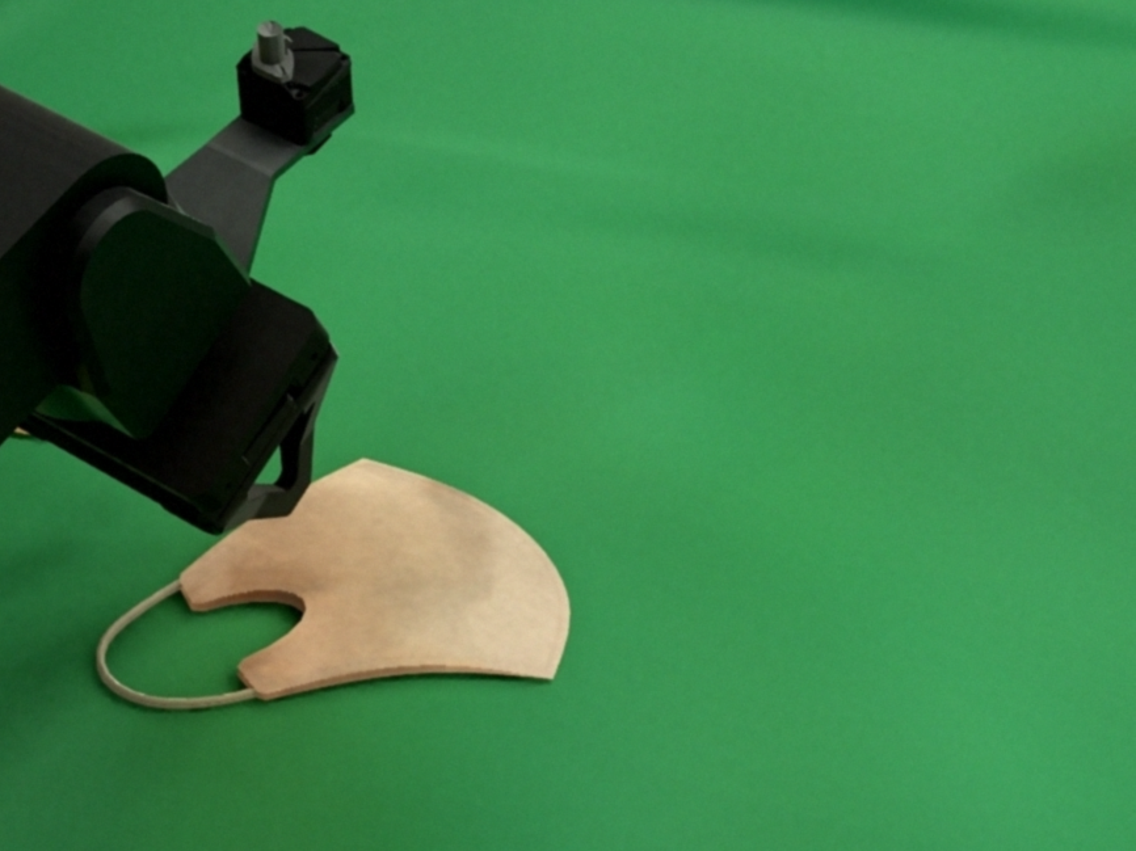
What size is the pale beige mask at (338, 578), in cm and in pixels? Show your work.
True span ≈ 13.1 cm
Edge pixels: (152, 594), (551, 561)
Apparent span = √((551 − 152)² + (594 − 561)²) = 400 px
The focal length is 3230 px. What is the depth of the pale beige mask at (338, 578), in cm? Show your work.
Distance = focal length × true span / apparent span = 3230 × 13.1 / 400 = 105.8 cm
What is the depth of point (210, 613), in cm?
103.0
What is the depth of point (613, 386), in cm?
114.0
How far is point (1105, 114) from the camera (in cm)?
130.8
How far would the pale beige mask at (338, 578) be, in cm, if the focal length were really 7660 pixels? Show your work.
Distance = focal length × true span / apparent span = 7660 × 13.1 / 400 = 250.9 cm
